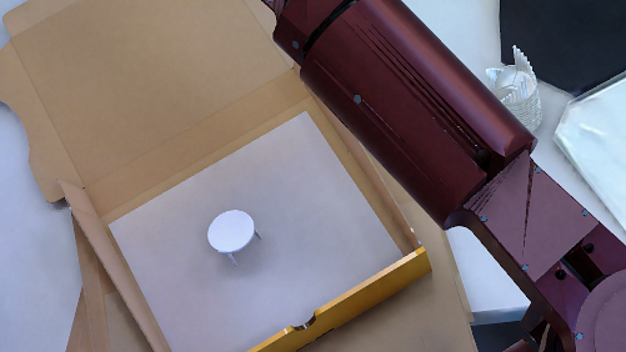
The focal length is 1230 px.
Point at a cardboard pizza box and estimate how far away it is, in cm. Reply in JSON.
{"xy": [178, 115], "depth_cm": 124.7}
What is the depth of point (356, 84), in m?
0.671
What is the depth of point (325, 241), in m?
1.134
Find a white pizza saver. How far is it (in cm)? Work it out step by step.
Position in the image: (226, 226)
Endpoints: (218, 251), (249, 215)
Size in pixels = √((249 − 218)² + (251 − 215)²) = 48 px
Actual size ≈ 4.3 cm
Distance = focal length × actual size ÷ size in pixels = 1230 × 4.3 ÷ 48 = 110.2 cm
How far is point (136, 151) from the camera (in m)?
1.234
